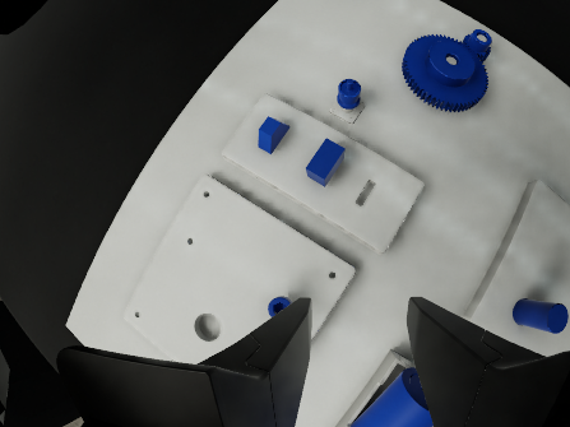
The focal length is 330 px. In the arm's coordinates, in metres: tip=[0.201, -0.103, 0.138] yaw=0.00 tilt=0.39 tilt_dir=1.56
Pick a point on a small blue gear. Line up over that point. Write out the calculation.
Small blue gear: pixel (472, 40)
Spot straight below the gripper: (347, 294)
Gap right in the image ≈ 0.093 m
Gap up in the image ≈ 0.175 m
Image right, in the arm's axes = (cos(yaw), sin(yaw)) = (cos(0.00), sin(0.00)) = (1.000, 0.000)
Image up, in the arm's axes = (-sin(yaw), cos(yaw)) = (0.000, 1.000)
Move = gap right × image right + gap up × image up = 0.093 × (1.000, 0.000) + 0.175 × (0.000, 1.000) = (0.093, 0.175) m
Target = tip + move = (0.201, -0.103) + (0.093, 0.175) = (0.294, 0.072) m
Distance to move = √(0.093² + 0.175²) = 0.198 m
Already lined up (within 0.02 m)? 0.198 ≥ 0.02, so no
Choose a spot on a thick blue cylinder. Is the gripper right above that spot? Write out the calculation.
Thick blue cylinder: pixel (397, 412)
Spot straight below the gripper: (347, 294)
Gap right in the image ≈ 0.023 m
Gap up in the image ≈ -0.055 m
Image right, in the arm's axes = (cos(yaw), sin(yaw)) = (cos(0.00), sin(0.00)) = (1.000, 0.000)
Image up, in the arm's axes = (-sin(yaw), cos(yaw)) = (0.000, 1.000)
Move = gap right × image right + gap up × image up = 0.023 × (1.000, 0.000) + (-0.055) × (0.000, 1.000) = (0.023, -0.055) m
Target = tip + move = (0.201, -0.103) + (0.023, -0.055) = (0.224, -0.158) m
Distance to move = √(0.023² + (-0.055)²) = 0.060 m
Lined up (within 0.02 m)? 0.060 ≥ 0.02, so no
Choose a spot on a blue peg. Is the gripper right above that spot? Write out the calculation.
Blue peg: pixel (531, 316)
Spot straight below the gripper: (347, 294)
Gap right in the image ≈ 0.102 m
Gap up in the image ≈ -0.013 m
Image right, in the arm's axes = (cos(yaw), sin(yaw)) = (cos(0.00), sin(0.00)) = (1.000, 0.000)
Image up, in the arm's axes = (-sin(yaw), cos(yaw)) = (0.000, 1.000)
Move = gap right × image right + gap up × image up = 0.102 × (1.000, 0.000) + (-0.013) × (0.000, 1.000) = (0.102, -0.013) m
Target = tip + move = (0.201, -0.103) + (0.102, -0.013) = (0.303, -0.116) m
Distance to move = √(0.102² + (-0.013)²) = 0.103 m
Lined up (within 0.02 m)? 0.103 ≥ 0.02, so no
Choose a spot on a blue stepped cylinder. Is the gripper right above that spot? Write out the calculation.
Blue stepped cylinder: pixel (348, 94)
Spot straight below the gripper: (347, 294)
Gap right in the image ≈ 0.001 m
Gap up in the image ≈ 0.114 m
Image right, in the arm's axes = (cos(yaw), sin(yaw)) = (cos(0.00), sin(0.00)) = (1.000, 0.000)
Image up, in the arm's axes = (-sin(yaw), cos(yaw)) = (0.000, 1.000)
Move = gap right × image right + gap up × image up = 0.001 × (1.000, 0.000) + 0.114 × (0.000, 1.000) = (0.001, 0.114) m
Target = tip + move = (0.201, -0.103) + (0.001, 0.114) = (0.202, 0.011) m
Distance to move = √(0.001² + 0.114²) = 0.114 m
Lined up (within 0.02 m)? 0.114 ≥ 0.02, so no
